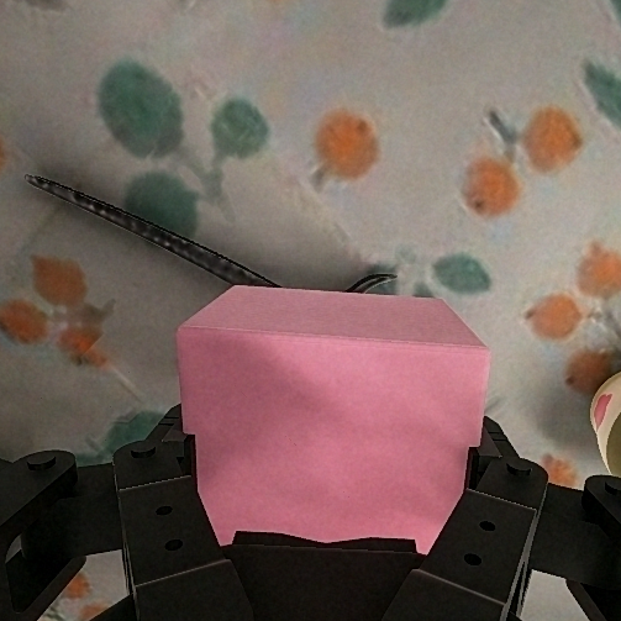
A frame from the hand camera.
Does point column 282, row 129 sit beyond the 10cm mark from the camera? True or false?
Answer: true
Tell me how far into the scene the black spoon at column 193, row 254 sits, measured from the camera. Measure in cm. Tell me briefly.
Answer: About 21.2cm.
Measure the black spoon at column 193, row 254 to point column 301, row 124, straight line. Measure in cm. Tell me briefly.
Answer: The distance is about 6.8cm.
